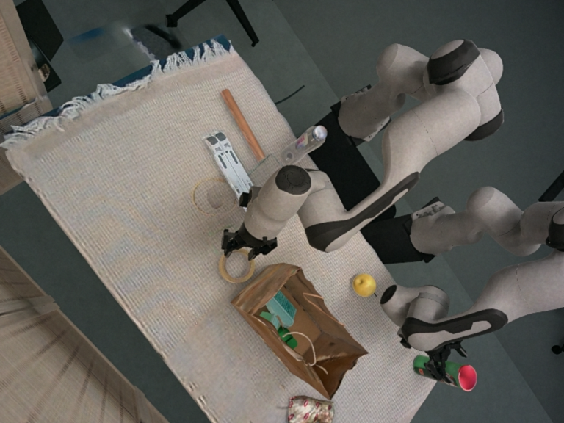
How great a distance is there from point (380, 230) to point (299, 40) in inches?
51.57

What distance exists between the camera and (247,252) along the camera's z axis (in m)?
1.173

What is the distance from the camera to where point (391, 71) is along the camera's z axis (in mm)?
1090

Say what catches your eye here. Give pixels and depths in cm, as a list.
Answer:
- brown paper bag (324, 343): 120.5 cm
- brown stick (250, 142): 126.1 cm
- yellow tape roll (249, 264): 118.9 cm
- clear water bottle (288, 155): 127.0 cm
- folded laptop stand (244, 184): 123.9 cm

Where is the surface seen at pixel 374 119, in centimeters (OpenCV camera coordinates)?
(30.5, -30.5, 131.6)

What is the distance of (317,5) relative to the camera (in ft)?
7.910

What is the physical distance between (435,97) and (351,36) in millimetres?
1905

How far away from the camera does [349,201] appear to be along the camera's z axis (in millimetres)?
2069

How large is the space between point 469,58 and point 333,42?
1782 millimetres

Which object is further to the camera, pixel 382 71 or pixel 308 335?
pixel 308 335

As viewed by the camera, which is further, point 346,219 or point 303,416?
point 303,416

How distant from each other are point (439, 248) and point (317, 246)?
762 millimetres

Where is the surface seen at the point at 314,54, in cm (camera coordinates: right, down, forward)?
(19.2, -92.1, 234.0)

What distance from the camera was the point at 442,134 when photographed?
0.754m

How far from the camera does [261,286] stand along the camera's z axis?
104.4cm

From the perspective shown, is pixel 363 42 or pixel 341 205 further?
pixel 363 42

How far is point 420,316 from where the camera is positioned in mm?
1008

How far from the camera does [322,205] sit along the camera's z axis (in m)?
0.808
